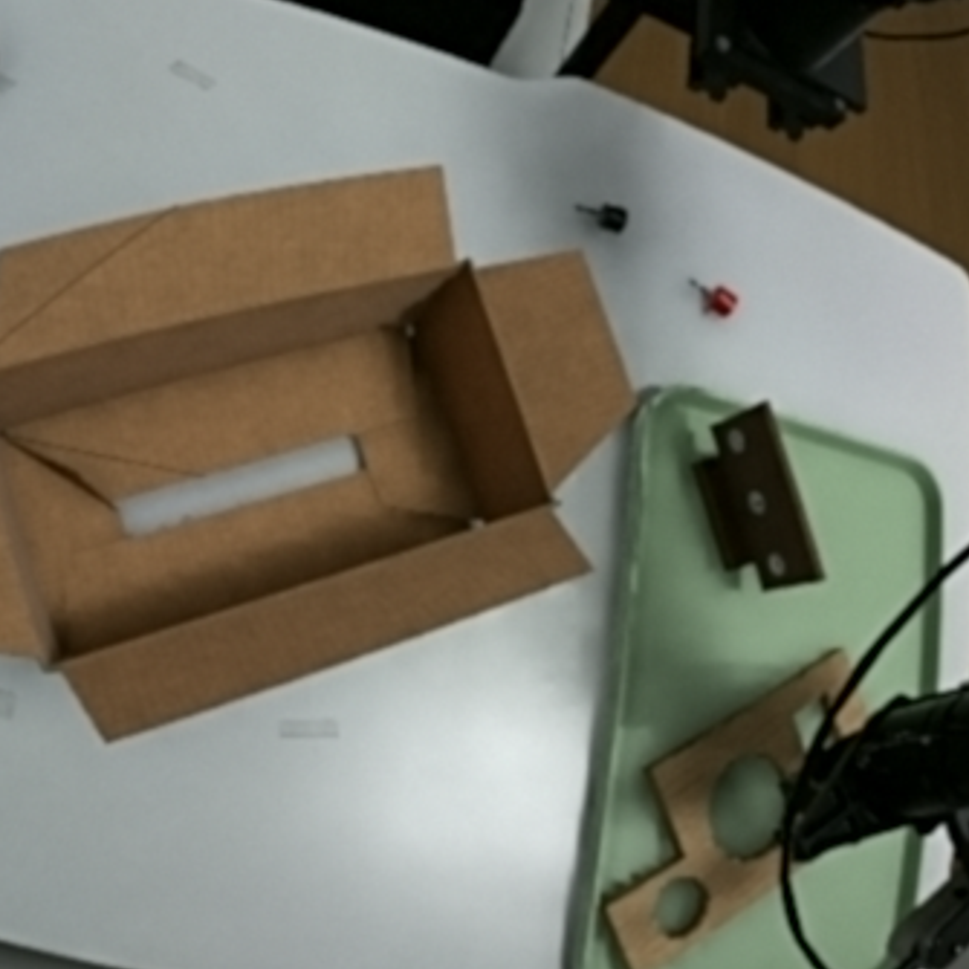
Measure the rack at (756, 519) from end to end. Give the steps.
True size ≈ 10.6 cm
Endpoints: (724, 419), (781, 589)
Size in the image = sqrt((781 - 724)^2 + (589 - 419)^2) = 179 px
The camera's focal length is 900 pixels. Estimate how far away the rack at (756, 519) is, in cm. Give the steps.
Distance from the camera = focal length * true size / size in the image = 900 * 10.6 / 179 = 53.3 cm
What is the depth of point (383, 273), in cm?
39.8
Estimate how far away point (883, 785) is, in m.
0.395
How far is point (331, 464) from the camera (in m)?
0.471
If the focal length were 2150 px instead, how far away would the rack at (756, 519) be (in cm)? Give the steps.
Distance from the camera = focal length * true size / size in the image = 2150 * 10.6 / 179 = 127.3 cm
